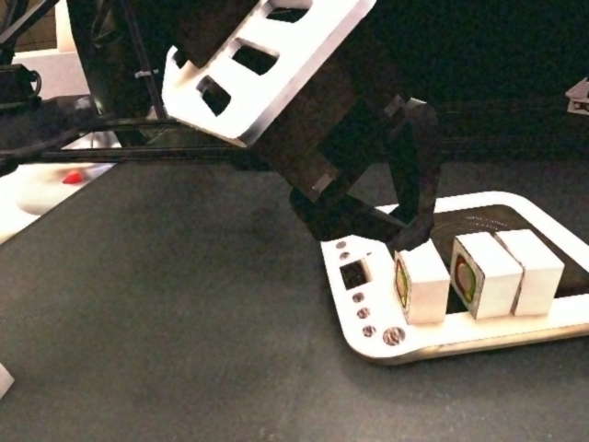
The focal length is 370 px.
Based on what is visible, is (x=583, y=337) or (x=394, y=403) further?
(x=583, y=337)

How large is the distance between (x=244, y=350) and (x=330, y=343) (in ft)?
0.202

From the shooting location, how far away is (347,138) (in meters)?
0.104

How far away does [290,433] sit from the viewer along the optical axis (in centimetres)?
21.1

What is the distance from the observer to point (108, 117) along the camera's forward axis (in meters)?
0.764

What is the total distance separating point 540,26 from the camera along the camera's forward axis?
0.546 m

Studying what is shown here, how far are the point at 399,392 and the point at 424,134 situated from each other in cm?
17.2

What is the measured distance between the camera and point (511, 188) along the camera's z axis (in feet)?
1.338

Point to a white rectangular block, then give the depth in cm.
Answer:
[534, 298], 21.1 cm

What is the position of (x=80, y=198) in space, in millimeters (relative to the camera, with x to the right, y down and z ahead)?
(-293, -31, 508)

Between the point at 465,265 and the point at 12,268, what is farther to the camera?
the point at 12,268

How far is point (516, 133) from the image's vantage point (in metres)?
0.536

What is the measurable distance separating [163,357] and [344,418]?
134 mm

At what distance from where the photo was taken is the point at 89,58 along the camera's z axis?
2.619ft

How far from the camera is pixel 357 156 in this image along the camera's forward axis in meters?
0.107

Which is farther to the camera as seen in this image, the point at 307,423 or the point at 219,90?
the point at 307,423

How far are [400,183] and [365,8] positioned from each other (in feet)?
0.258

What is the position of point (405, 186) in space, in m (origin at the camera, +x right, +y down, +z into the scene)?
(0.042, -0.013, 0.139)
